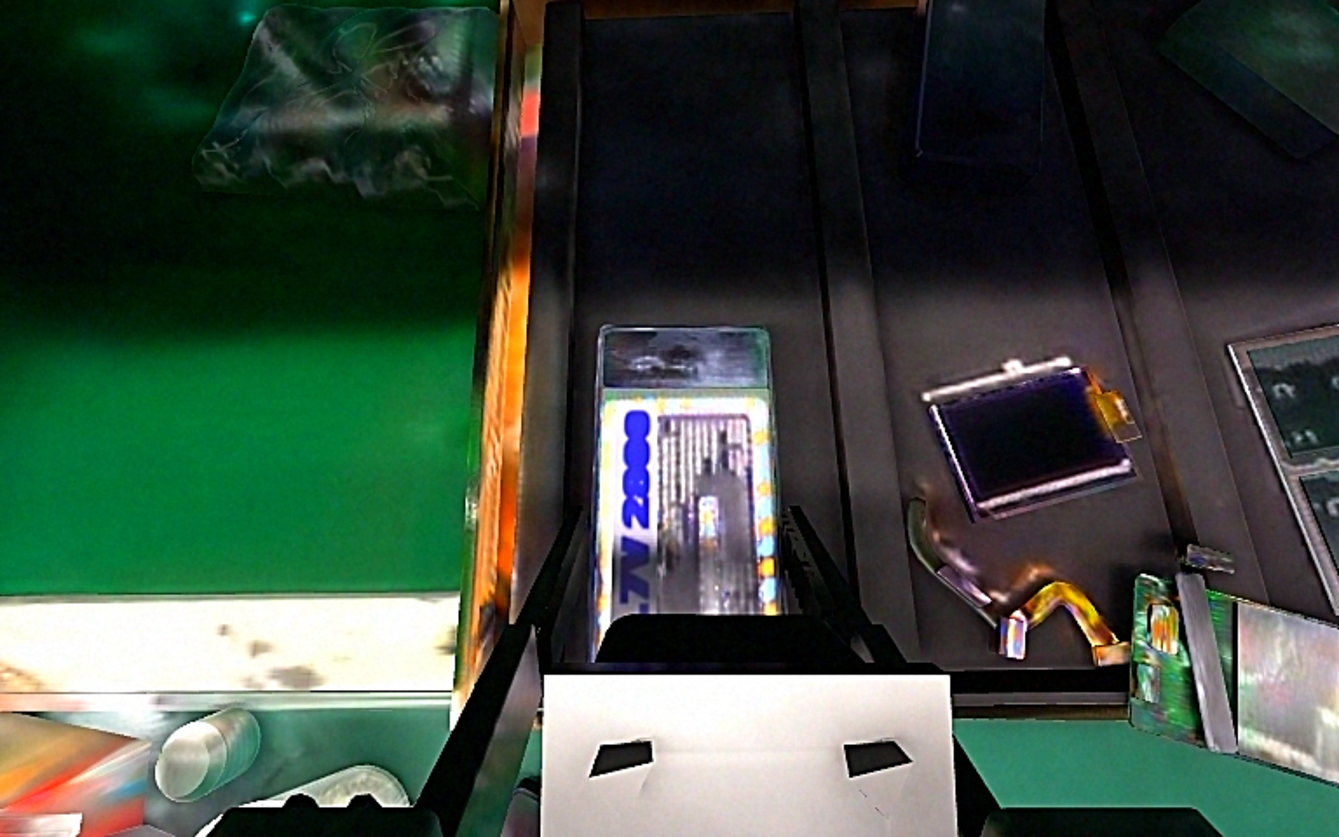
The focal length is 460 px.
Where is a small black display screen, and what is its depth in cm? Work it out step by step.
Pixel: (1039, 431)
Opposite edges: (948, 467), (1132, 417)
Span in pixels = sqrt((1132 - 948)^2 + (467 - 417)^2) = 191 px
Real span ≈ 7.9 cm
Distance from the camera = focal length * real span / span in pixels = 460 * 7.9 / 191 = 19.0 cm
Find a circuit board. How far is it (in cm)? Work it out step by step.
Pixel: (1200, 696)
Opposite edges: (1216, 751), (1259, 603)
Span in pixels = sqrt((1259 - 1216)^2 + (751 - 603)^2) = 154 px
Real span ≈ 5.5 cm
Distance from the camera = focal length * real span / span in pixels = 460 * 5.5 / 154 = 16.4 cm
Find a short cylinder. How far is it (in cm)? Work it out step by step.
Pixel: (194, 752)
Opposite edges: (191, 723), (224, 784)
Span in pixels = sqrt((224 - 191)^2 + (784 - 723)^2) = 69 px
Real span ≈ 3.2 cm
Distance from the camera = focal length * real span / span in pixels = 460 * 3.2 / 69 = 21.3 cm
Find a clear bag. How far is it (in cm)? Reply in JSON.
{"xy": [363, 119], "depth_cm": 28.6}
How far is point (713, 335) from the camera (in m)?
0.15
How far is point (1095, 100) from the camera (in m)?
0.22
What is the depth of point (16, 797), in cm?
19.4
